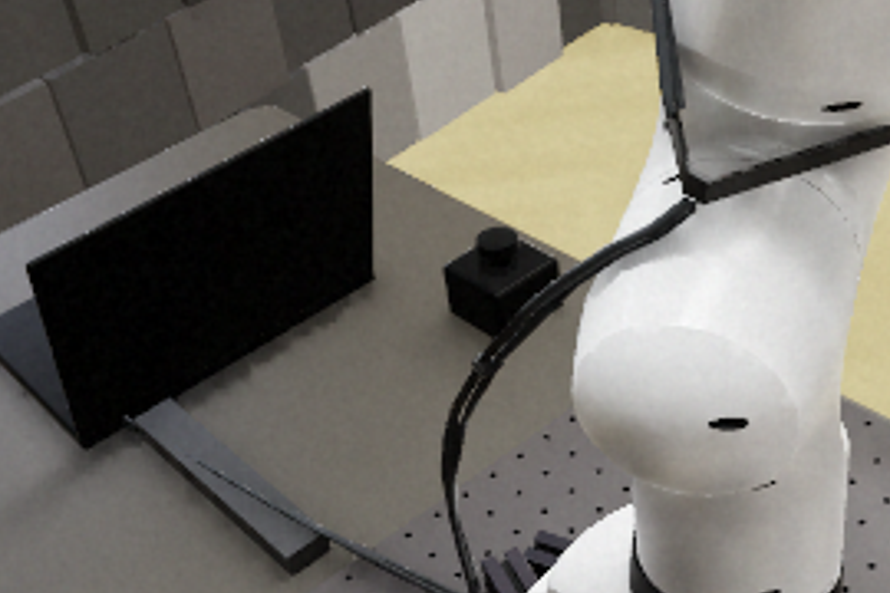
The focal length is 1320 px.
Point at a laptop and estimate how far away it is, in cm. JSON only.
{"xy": [153, 281], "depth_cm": 111.5}
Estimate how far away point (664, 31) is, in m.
0.505
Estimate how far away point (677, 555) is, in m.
0.676
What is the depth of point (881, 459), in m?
1.013
